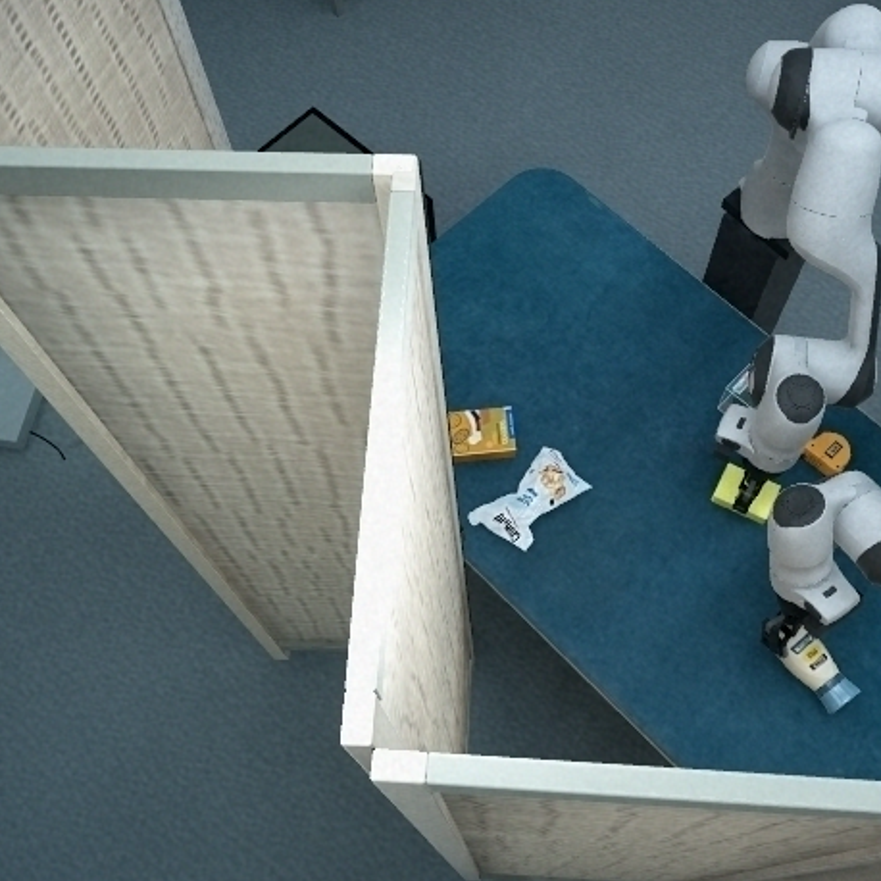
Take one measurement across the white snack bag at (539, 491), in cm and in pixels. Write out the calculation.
True span ≈ 17.3 cm
Edges: (496, 532), (567, 465)
Apparent span = √((567 - 496)² + (532 - 465)²) = 98 px
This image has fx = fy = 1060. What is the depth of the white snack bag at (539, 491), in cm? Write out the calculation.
Distance from the camera = focal length × true span / apparent span = 1060 × 17.3 / 98 = 187.1 cm
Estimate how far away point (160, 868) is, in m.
2.289
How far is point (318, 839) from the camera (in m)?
2.311
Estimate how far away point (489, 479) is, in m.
1.856
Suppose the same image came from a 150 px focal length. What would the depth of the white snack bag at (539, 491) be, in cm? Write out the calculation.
Distance from the camera = focal length × true span / apparent span = 150 × 17.3 / 98 = 26.5 cm
